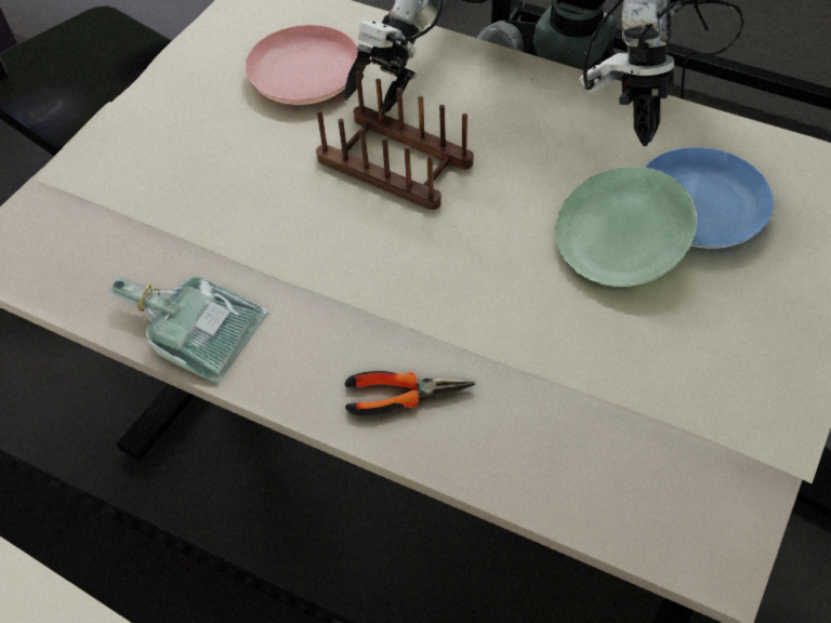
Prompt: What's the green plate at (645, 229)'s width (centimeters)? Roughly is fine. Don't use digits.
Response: nineteen centimetres

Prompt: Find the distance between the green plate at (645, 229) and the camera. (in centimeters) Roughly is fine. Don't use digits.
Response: one hundred thirty centimetres

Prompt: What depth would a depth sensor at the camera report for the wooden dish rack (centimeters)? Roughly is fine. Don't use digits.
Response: one hundred forty centimetres

